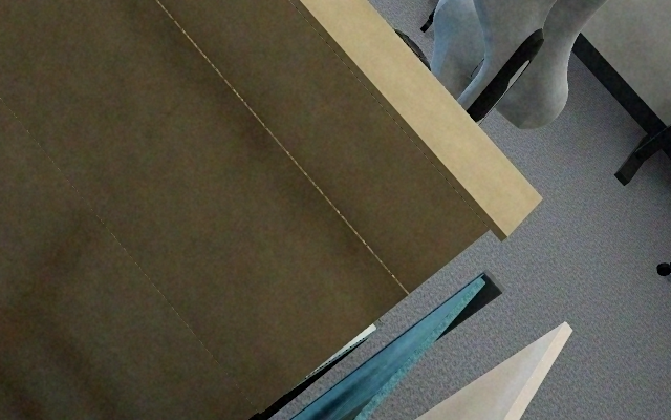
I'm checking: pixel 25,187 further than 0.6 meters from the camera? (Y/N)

Y

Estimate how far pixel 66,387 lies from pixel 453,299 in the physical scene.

Around 0.604 meters, point to point.

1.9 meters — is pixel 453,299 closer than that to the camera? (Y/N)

Y

